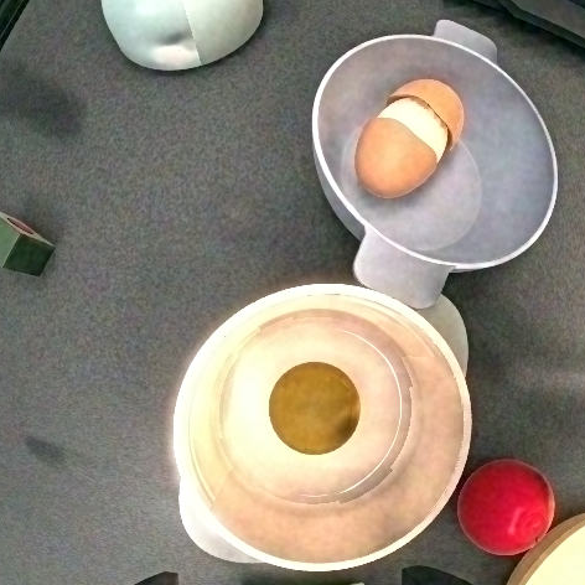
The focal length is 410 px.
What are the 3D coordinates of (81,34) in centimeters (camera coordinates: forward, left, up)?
(22.2, 14.9, 18.7)

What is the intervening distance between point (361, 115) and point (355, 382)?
0.474 feet

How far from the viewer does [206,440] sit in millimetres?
173

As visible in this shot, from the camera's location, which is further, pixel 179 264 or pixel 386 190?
pixel 179 264

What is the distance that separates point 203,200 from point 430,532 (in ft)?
0.739

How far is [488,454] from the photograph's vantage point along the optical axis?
199 mm

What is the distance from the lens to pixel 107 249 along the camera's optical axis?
0.206 metres

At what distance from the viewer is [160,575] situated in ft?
0.286

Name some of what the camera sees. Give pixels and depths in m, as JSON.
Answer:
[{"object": "brown egg", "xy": [394, 151], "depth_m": 0.172}, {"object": "green block", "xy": [21, 250], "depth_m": 0.176}, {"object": "red round toy", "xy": [505, 498], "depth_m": 0.154}, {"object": "golden-brown round toy", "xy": [321, 403], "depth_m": 0.157}]

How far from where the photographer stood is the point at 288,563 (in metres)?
0.137

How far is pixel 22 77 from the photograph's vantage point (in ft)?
0.714

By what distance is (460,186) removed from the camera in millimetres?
211

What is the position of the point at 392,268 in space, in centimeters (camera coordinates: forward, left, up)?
(15.3, -3.8, 0.9)

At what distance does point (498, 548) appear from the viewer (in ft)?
0.490

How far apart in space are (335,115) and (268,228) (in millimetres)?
69

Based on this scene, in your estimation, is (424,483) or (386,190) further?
(386,190)

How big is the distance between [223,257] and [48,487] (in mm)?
173
